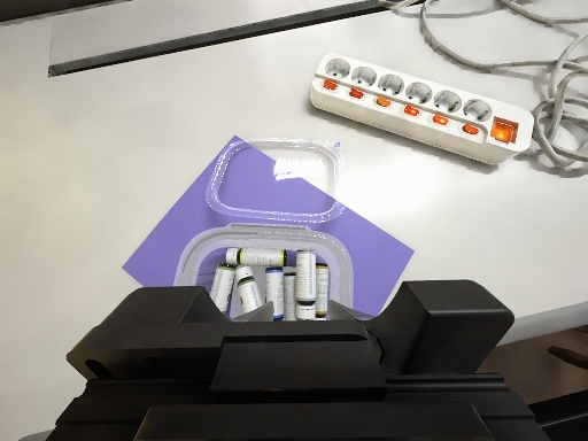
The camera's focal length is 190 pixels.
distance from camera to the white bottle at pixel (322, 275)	238 millimetres.
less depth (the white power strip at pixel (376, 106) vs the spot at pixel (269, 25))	The white power strip at pixel (376, 106).
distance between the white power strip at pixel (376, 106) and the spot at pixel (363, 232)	189 millimetres.
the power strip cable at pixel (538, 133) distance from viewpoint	276 millimetres.
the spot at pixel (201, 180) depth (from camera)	299 millimetres.
